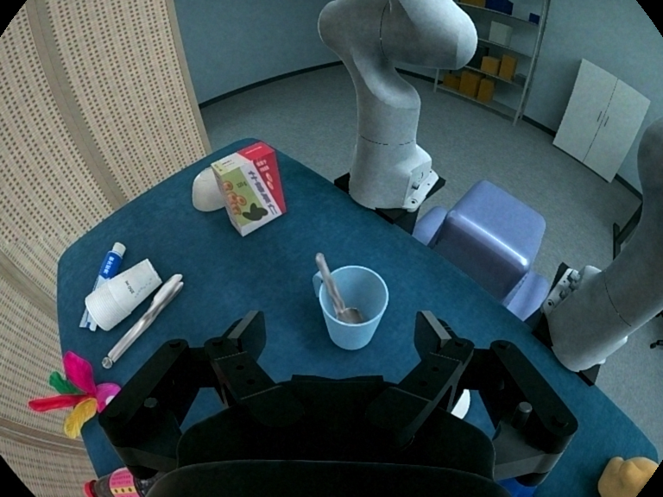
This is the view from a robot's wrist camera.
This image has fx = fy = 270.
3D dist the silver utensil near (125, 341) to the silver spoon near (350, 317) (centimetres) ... 38.0
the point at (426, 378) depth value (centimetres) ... 7.1
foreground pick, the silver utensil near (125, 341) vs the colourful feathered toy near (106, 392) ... colourful feathered toy
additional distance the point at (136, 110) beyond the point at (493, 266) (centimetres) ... 28.2
